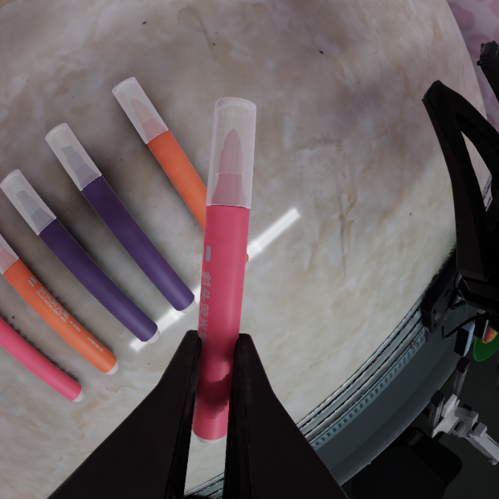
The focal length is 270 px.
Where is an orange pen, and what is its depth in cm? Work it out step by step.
Location: (169, 152)
Opposite edges: (175, 186), (196, 172)
Span in pixels = √((196 − 175)² + (186 − 172)²) = 25 px
Real span ≈ 1.4 cm
Depth = focal length × real span / span in pixels = 270 × 1.4 / 25 = 15.1 cm
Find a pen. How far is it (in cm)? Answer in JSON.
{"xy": [45, 372], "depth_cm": 14.6}
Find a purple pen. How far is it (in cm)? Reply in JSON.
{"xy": [81, 265], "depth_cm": 13.8}
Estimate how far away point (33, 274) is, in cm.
14.4
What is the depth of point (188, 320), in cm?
18.6
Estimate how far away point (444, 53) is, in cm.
21.1
